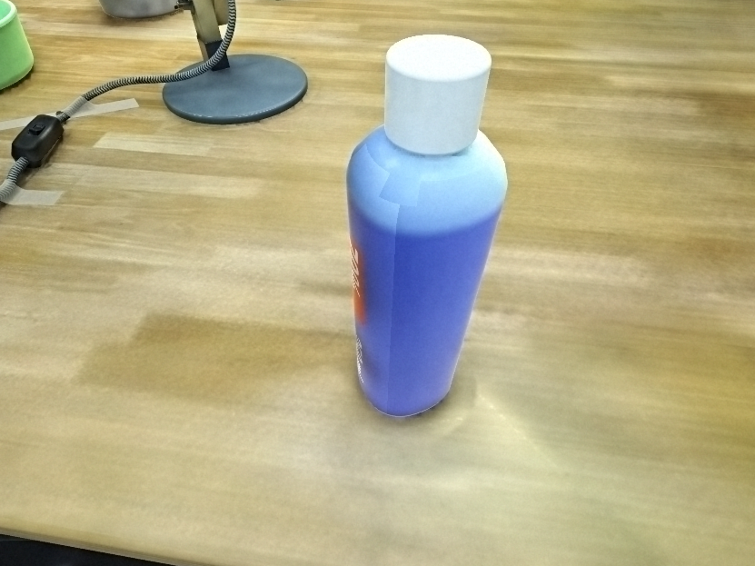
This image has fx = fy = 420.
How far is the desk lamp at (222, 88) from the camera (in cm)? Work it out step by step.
Real span ~ 14.9 cm
Edge pixels: (162, 88), (307, 88)
Span in the image = 307 - 162 = 145 px
Distance = focal length * real span / span in the image = 420 * 14.9 / 145 = 43.2 cm
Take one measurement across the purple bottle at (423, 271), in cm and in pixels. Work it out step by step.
Real span ~ 4.6 cm
Edge pixels: (351, 268), (482, 275)
Span in the image = sqrt((482 - 351)**2 + (275 - 268)**2) = 131 px
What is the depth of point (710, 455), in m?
0.206
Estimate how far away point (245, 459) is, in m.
0.205
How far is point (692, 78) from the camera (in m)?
0.463
